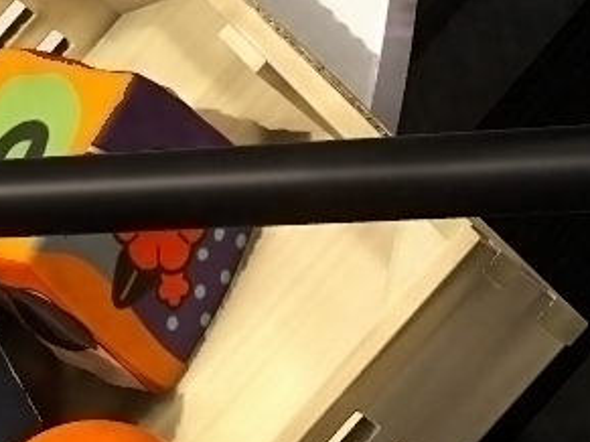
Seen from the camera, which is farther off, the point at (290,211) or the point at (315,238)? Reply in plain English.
Seen from the camera, of the point at (290,211) and the point at (315,238) the further one is the point at (315,238).
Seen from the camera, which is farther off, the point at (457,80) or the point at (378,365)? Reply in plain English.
Seen from the camera, of the point at (457,80) and the point at (378,365) the further one is the point at (457,80).
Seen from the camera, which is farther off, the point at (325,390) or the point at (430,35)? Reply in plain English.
Seen from the camera, of the point at (325,390) and the point at (430,35) the further one is the point at (430,35).
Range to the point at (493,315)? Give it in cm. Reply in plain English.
The range from the camera to the point at (493,315) is 84.3 cm.
